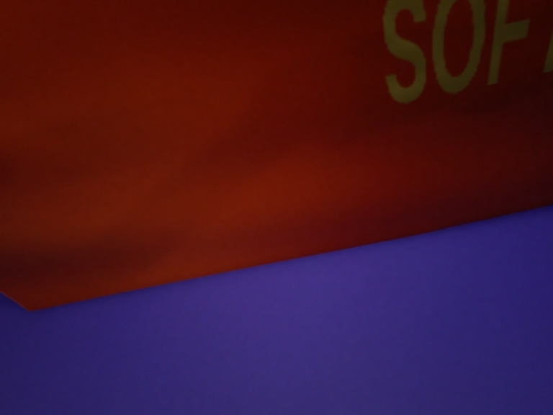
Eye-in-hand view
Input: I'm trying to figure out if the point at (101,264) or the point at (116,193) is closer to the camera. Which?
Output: the point at (116,193)
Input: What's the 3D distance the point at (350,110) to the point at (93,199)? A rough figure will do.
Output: 0.24 meters
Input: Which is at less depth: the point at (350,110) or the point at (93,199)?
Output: the point at (350,110)
